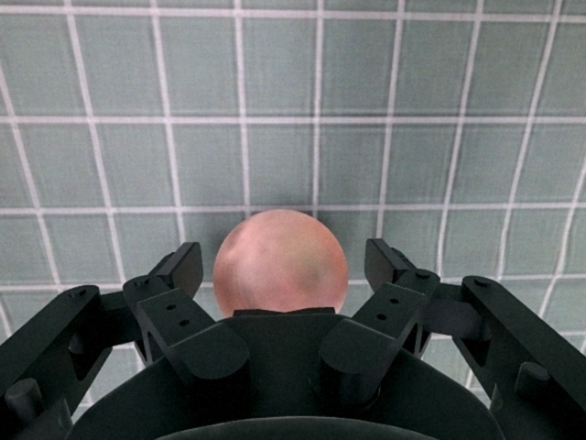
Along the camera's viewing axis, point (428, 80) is 14.6 cm out.
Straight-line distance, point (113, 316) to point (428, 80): 17.3 cm.
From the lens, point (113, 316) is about 9.5 cm away.
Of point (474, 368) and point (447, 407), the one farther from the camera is point (474, 368).
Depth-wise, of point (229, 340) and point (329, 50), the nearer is point (229, 340).
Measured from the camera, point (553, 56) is 14.5 cm away.
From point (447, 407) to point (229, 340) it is 4.5 cm.
